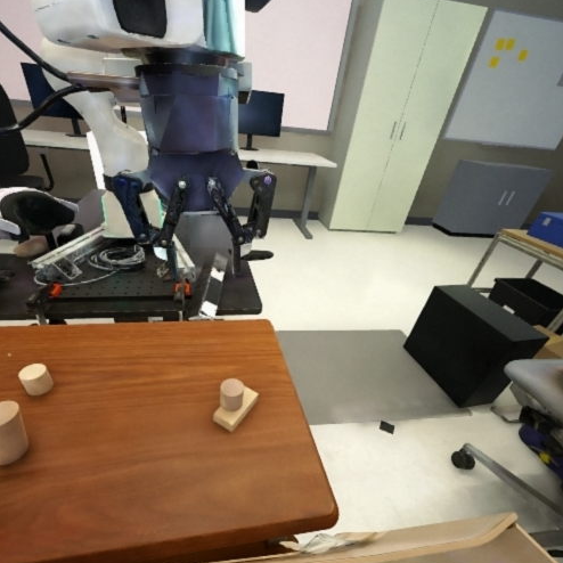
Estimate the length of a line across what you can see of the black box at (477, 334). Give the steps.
True size ≈ 47.2 cm
Endpoints: (443, 389), (497, 304)
Size in pixels = sqrt((497 - 443)^2 + (389 - 304)^2) = 101 px
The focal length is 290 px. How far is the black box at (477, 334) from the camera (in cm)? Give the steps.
Depth = focal length * true size / size in pixels = 290 * 47.2 / 101 = 135.5 cm
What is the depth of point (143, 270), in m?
0.72
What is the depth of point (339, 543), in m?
0.24
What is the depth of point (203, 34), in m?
0.18
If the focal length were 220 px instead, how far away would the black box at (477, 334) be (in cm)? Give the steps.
Depth = focal length * true size / size in pixels = 220 * 47.2 / 101 = 102.8 cm
